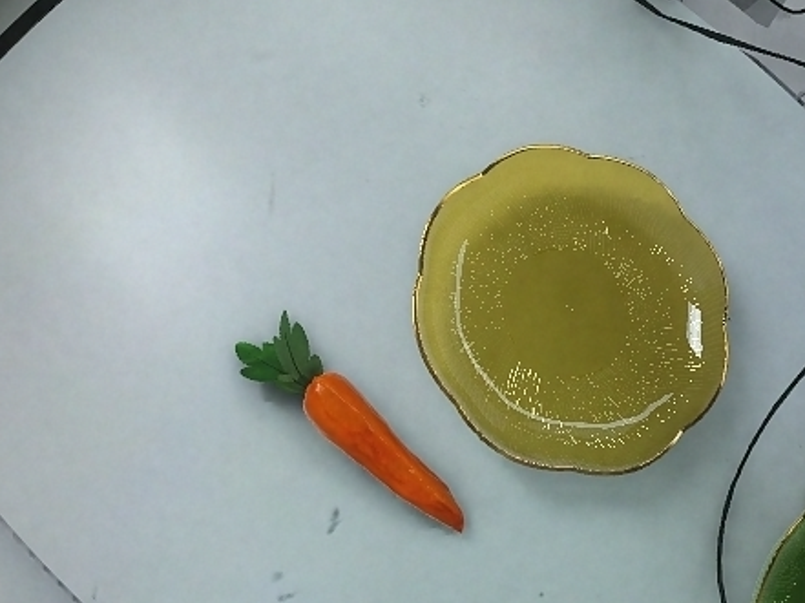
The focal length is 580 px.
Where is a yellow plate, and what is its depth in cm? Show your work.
Pixel: (570, 289)
Edge pixels: (469, 178), (673, 443)
Size in pixels = √((673 − 469)² + (443 − 178)²) = 334 px
Physical size ≈ 24.5 cm
Distance = focal length × physical size ÷ size in pixels = 580 × 24.5 ÷ 334 = 42.5 cm
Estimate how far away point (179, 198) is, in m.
0.41
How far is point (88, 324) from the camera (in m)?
0.39
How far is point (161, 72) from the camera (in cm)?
42.4
